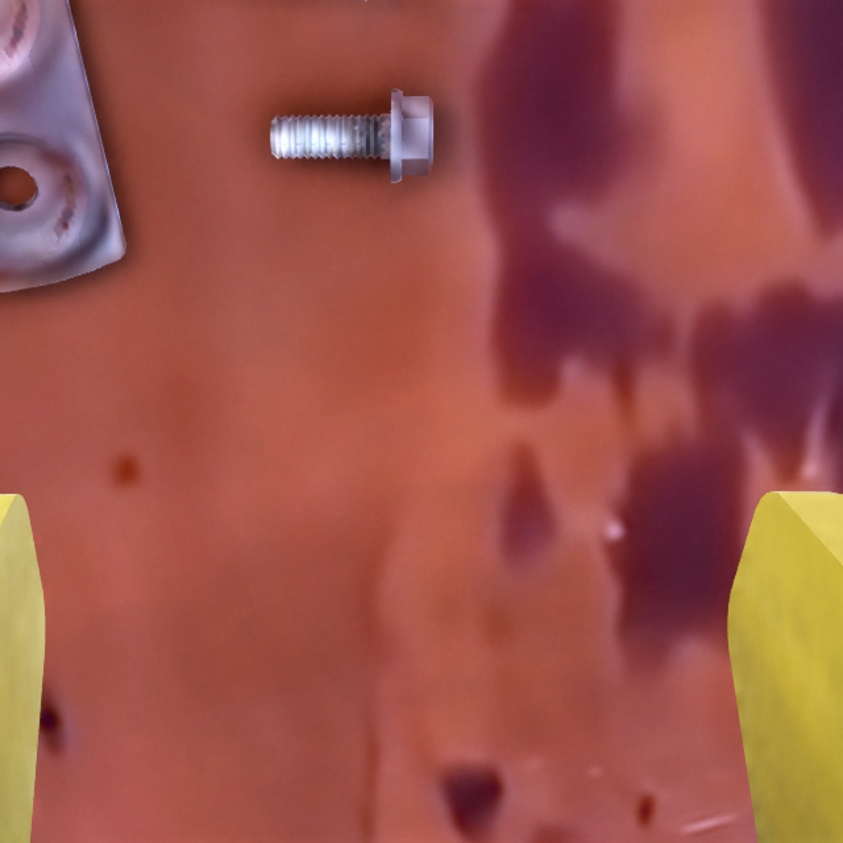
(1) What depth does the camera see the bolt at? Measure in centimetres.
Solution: 17.3 cm.
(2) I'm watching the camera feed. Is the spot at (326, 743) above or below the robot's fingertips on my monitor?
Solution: Below.
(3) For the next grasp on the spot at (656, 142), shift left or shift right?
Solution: Right.
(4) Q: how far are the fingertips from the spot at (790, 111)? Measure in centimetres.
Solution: 12.7 cm.
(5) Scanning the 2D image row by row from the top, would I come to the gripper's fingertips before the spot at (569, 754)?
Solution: Yes.
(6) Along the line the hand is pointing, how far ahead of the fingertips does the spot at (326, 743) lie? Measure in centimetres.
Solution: 8.7 cm.
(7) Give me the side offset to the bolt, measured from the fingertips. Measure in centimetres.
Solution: 0.9 cm right.
